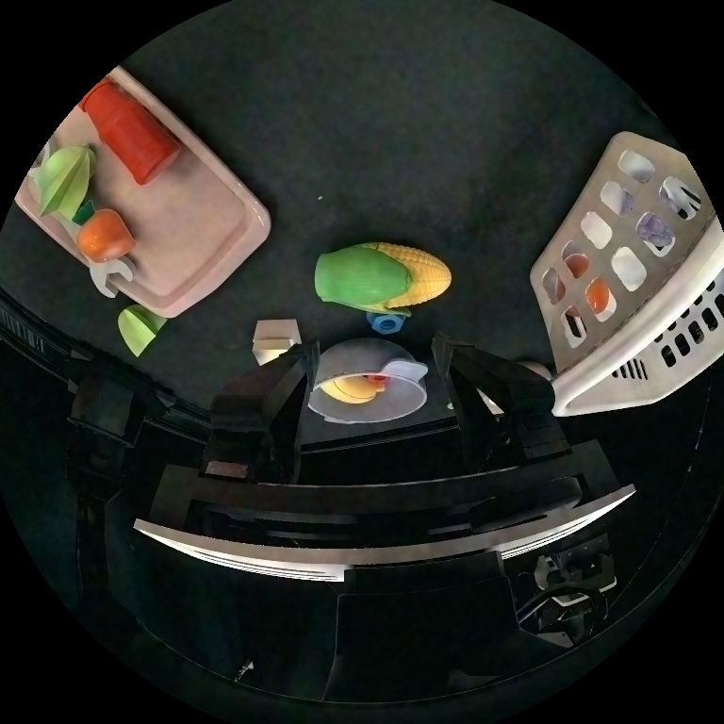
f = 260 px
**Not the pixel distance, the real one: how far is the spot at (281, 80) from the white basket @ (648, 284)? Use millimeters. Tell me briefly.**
Measured point to point, the spot at (281, 80) and the white basket @ (648, 284) are 193 millimeters apart.

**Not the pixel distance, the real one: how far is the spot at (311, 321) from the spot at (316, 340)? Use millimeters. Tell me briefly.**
Measured point to point, the spot at (311, 321) and the spot at (316, 340) are 91 millimeters apart.

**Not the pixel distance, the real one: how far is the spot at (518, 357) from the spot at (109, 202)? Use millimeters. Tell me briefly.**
Measured point to point, the spot at (518, 357) and the spot at (109, 202) are 425 millimeters apart.

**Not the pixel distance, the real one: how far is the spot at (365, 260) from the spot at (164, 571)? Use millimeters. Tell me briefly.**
Measured point to point, the spot at (365, 260) and the spot at (164, 571) are 702 millimeters apart.

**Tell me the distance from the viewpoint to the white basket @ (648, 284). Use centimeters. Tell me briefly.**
The camera sees the white basket @ (648, 284) at a depth of 6.6 centimeters.

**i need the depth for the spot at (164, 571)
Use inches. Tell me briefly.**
From where the picture was taken, the spot at (164, 571) is about 13.1 inches away.

